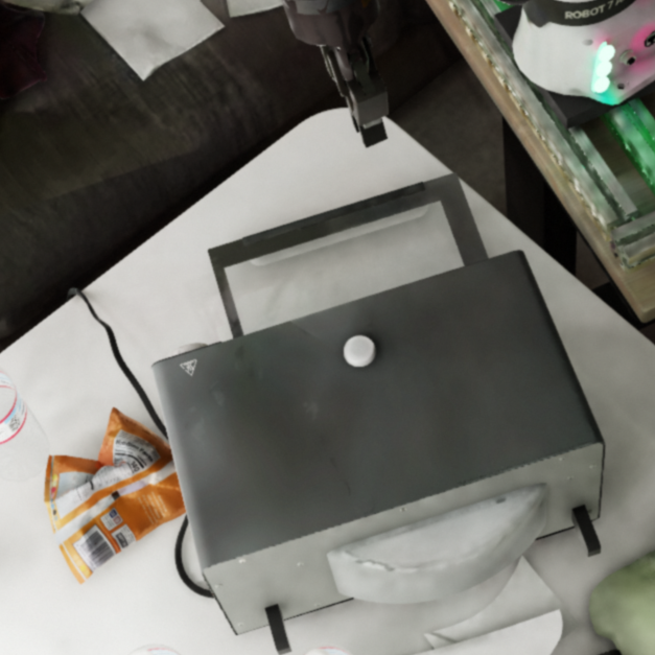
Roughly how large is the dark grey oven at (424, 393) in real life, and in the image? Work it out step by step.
Physical size ≈ 35.4 cm
Opposite edges: (176, 473), (564, 349)
Apparent size = √((564 - 176)² + (473 - 349)²) = 407 px
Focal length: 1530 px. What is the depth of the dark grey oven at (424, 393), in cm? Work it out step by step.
Distance from the camera = focal length · physical size / apparent size = 1530 · 35.4 / 407 = 133.1 cm
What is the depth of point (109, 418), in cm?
158.8
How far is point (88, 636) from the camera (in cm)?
146.0
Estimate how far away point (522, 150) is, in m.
1.846
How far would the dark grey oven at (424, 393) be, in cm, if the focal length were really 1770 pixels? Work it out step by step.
Distance from the camera = focal length · physical size / apparent size = 1770 · 35.4 / 407 = 154.0 cm
